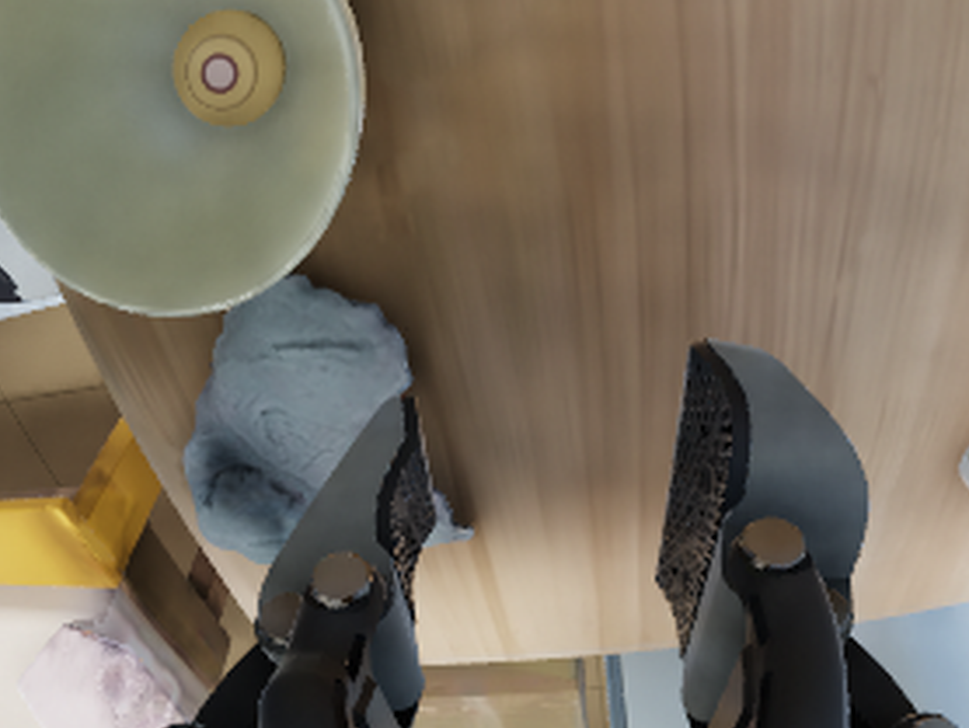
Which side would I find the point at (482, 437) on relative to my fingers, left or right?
left

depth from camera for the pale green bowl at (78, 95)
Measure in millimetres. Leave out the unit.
155

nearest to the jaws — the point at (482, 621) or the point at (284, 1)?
point at (284, 1)

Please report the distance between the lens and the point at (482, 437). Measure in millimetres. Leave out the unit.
284

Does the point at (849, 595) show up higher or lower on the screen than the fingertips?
lower

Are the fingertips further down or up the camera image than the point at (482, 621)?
up

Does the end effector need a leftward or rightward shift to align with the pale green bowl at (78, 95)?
left

